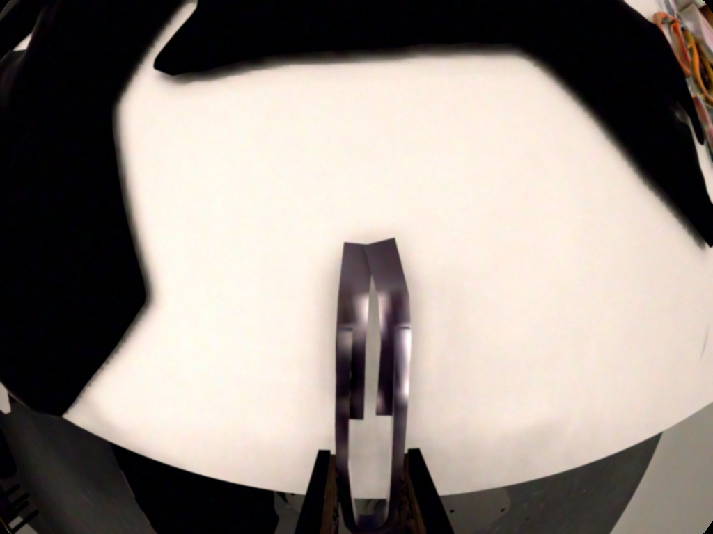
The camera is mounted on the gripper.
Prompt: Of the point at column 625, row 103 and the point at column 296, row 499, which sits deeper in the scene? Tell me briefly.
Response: The point at column 296, row 499 is deeper.

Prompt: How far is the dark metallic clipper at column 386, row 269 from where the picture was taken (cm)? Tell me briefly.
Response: 8.6 cm, roughly.

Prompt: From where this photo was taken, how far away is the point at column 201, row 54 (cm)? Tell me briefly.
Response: I'd say 10.3 cm.

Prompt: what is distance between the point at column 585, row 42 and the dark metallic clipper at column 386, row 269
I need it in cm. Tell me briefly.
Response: My estimate is 16.6 cm.

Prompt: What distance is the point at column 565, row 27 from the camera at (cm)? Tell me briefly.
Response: 9.6 cm from the camera.

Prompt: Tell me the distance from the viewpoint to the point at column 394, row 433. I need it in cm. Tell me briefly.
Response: The depth is 8.2 cm.

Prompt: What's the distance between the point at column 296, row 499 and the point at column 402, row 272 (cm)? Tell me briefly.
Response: Around 79.0 cm, point to point.

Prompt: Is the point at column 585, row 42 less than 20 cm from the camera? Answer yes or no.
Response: yes

